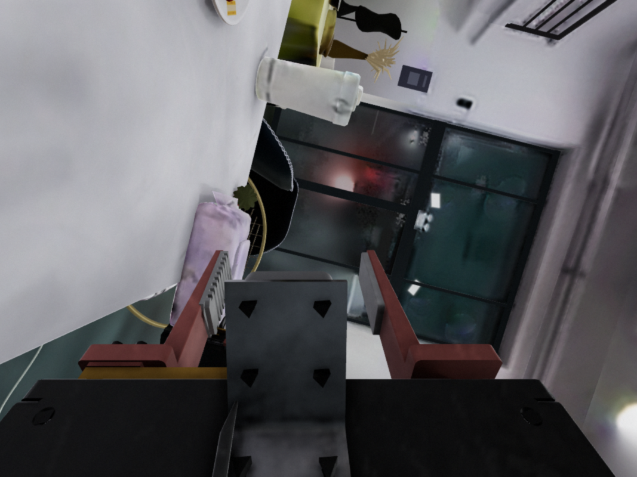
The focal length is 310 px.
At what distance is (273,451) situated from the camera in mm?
66

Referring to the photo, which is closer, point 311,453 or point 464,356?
point 311,453

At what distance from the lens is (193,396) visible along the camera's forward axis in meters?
0.08

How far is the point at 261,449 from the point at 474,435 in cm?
4.9

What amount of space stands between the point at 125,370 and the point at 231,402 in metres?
0.04

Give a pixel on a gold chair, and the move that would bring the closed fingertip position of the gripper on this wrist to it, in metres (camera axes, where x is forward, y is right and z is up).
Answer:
[257,262], offset (0.977, -0.221, -0.076)

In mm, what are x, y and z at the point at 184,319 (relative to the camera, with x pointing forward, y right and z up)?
(117, -53, -32)

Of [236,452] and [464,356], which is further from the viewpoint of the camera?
[464,356]

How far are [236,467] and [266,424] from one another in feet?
0.04

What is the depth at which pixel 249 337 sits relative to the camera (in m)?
0.07

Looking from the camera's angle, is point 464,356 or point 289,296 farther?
point 464,356

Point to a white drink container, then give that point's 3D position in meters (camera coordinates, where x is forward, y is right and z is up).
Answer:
(278,89), at (0.489, -0.066, 0.236)

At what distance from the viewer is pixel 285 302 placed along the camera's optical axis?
0.222 ft

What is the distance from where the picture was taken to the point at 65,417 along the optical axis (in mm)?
72

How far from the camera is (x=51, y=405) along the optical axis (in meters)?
0.07

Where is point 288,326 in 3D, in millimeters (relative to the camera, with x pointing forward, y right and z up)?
(68, -7, -20)

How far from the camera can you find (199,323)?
0.12 metres

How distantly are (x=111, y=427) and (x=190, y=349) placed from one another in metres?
0.04

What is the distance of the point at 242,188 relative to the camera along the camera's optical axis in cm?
52.1
